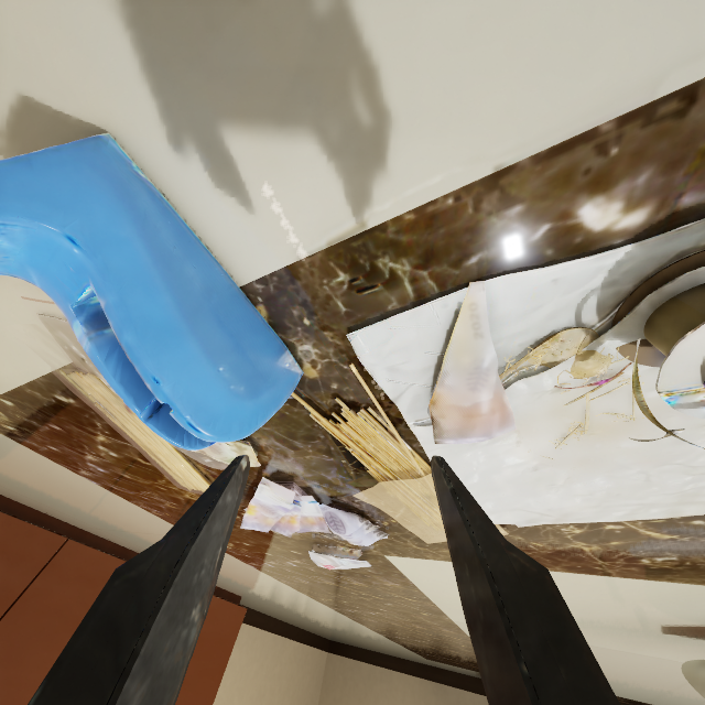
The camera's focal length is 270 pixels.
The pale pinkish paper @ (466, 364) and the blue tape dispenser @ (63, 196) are 0.24 meters apart.
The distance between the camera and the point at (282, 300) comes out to 0.20 meters.
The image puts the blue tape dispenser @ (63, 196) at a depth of 0.13 meters.
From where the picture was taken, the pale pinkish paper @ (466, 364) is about 0.18 meters away.
